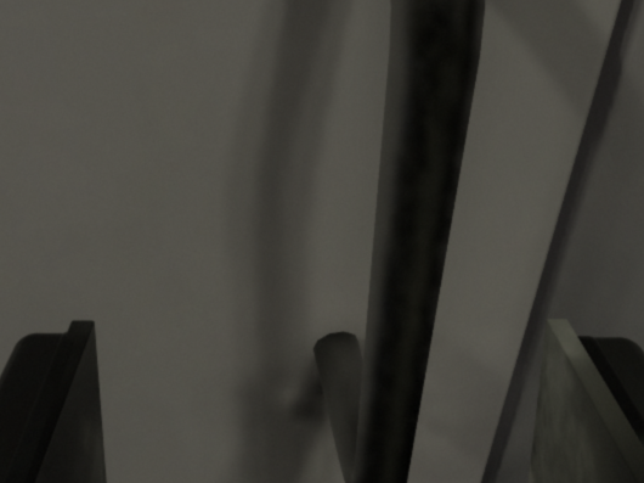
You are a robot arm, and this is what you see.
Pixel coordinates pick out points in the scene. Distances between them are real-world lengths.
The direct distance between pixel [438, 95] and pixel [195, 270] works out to 0.072 metres.
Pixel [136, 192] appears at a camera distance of 0.134 metres.
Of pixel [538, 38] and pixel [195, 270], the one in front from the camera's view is pixel [538, 38].
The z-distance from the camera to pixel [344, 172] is 0.139 metres.
